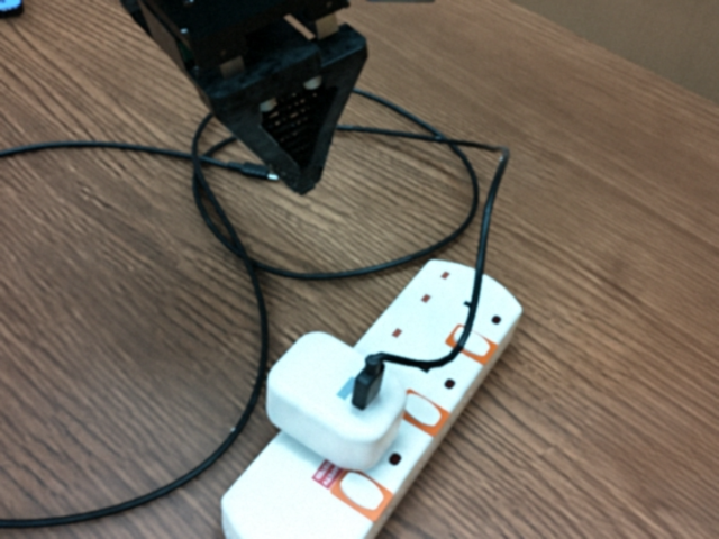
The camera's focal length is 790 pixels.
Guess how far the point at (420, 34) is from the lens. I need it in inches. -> 27.1 inches
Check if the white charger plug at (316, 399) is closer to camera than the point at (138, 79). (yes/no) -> yes
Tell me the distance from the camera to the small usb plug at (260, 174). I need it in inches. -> 20.9 inches
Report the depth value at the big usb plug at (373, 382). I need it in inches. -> 13.1 inches
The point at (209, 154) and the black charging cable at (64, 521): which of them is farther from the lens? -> the point at (209, 154)
